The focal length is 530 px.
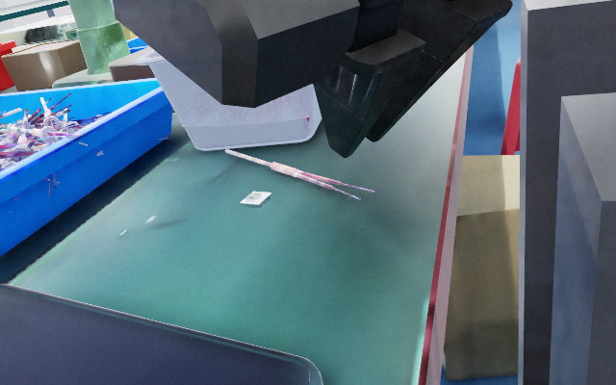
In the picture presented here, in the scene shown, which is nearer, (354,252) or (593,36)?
(354,252)

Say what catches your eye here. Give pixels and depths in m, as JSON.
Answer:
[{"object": "scrap", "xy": [253, 198], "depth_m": 0.269}]

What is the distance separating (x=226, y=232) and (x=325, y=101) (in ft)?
0.255

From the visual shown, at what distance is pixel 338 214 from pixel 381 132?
42 mm

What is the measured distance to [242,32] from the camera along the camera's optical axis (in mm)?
115

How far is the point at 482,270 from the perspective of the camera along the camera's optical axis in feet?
3.258

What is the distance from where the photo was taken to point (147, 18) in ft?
0.448

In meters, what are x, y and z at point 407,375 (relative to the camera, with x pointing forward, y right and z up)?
(0.150, 0.028, -0.052)

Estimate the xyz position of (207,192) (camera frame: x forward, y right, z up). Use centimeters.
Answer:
(28.8, -5.5, 0.0)

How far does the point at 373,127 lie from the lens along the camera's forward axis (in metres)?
0.239

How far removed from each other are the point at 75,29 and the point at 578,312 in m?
0.723

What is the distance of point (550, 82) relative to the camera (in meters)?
0.634

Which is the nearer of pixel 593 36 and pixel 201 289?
pixel 201 289

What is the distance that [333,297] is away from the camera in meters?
0.187

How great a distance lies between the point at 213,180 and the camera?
11.92 inches

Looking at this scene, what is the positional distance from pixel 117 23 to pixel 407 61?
1.402 feet

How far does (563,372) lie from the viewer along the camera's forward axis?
0.350 meters

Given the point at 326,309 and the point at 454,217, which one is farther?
the point at 454,217
